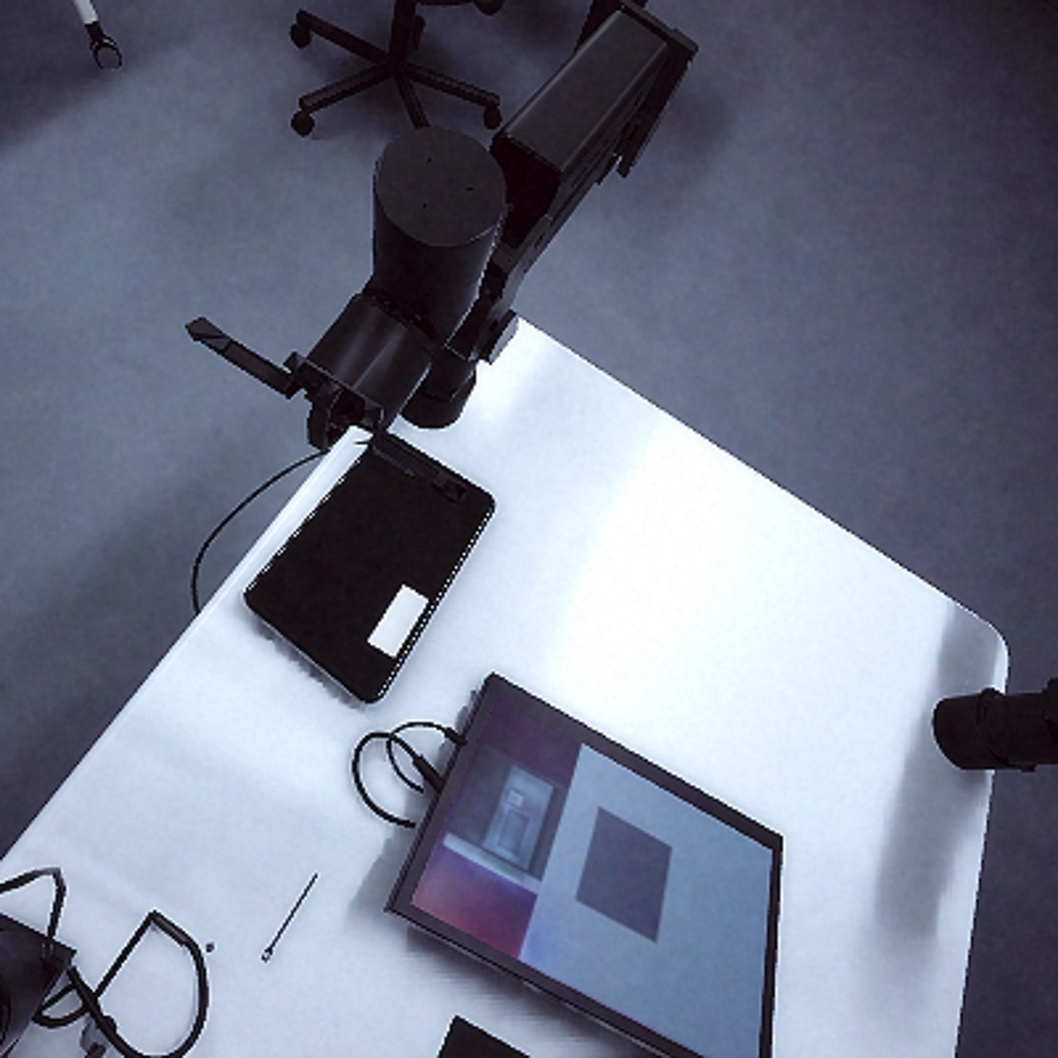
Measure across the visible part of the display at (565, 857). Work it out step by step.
Physical size ≈ 27.3 cm
Edges: (439, 792), (775, 967)
Size in the image = √((775 - 439)² + (967 - 792)²) = 379 px
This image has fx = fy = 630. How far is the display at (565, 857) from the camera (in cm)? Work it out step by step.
Distance from the camera = focal length · physical size / size in the image = 630 · 27.3 / 379 = 45.4 cm
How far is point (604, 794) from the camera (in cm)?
47.3
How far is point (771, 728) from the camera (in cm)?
55.9
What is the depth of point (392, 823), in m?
0.453
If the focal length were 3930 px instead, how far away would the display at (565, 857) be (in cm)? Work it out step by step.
Distance from the camera = focal length · physical size / size in the image = 3930 · 27.3 / 379 = 283.1 cm
